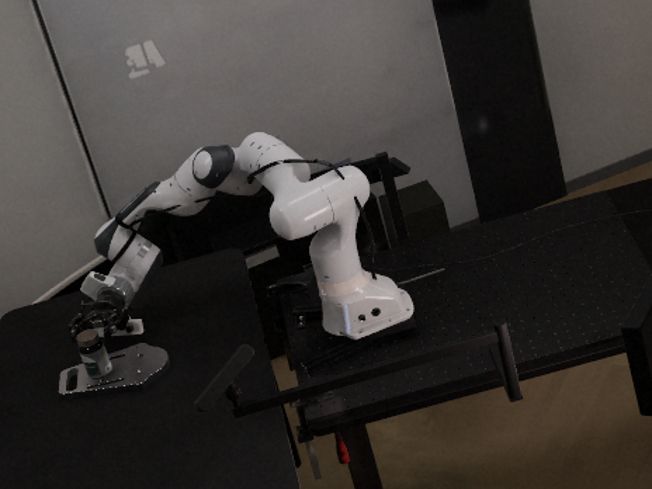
closer to viewer the spot at pixel column 540, row 406 vs the spot at pixel column 564, row 229 = spot at pixel column 564, row 229
the spot at pixel column 484, row 302 z distance from camera (feet) = 14.1
direct distance the spot at pixel column 156, row 191–the spot at pixel column 426, row 218 (feet) = 4.8
depth to the spot at pixel column 75, row 274 (feet) = 17.9
